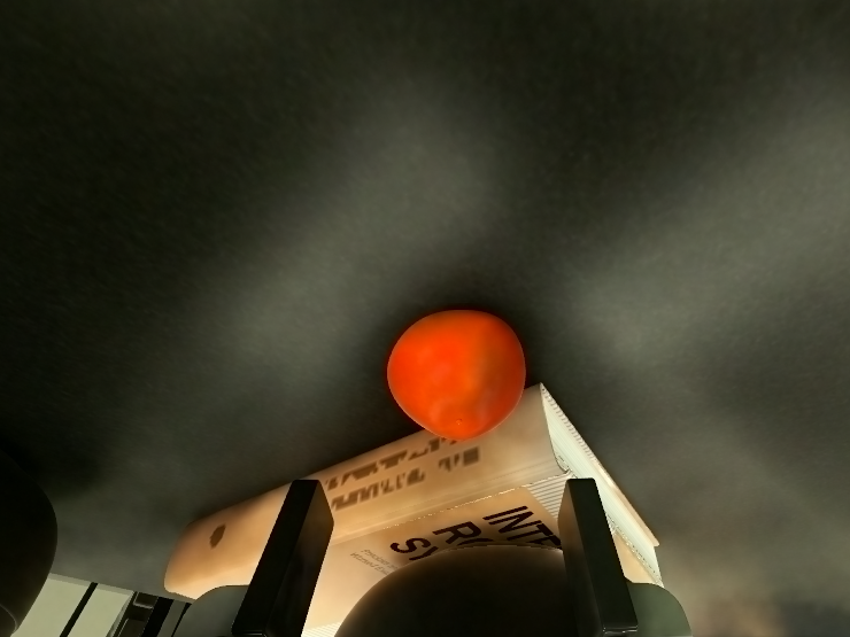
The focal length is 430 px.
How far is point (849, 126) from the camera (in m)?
0.117
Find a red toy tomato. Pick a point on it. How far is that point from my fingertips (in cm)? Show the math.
Where the fingertips would meet: pixel (447, 483), depth ≈ 12.3 cm
Red toy tomato: pixel (442, 393), depth ≈ 13.3 cm
Forward = object depth − fingertip depth = 13.3 − 12.3 = 1.0 cm
Right of the fingertips ≈ -0.2 cm
Down from the fingertips ≈ -2.5 cm
Straight-line distance = √(forward² + right² + down²) = √(1.0² + (-0.2)² + (-2.5)²) = 2.7 cm
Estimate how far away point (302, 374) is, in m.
0.184
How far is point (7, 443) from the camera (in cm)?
21.8
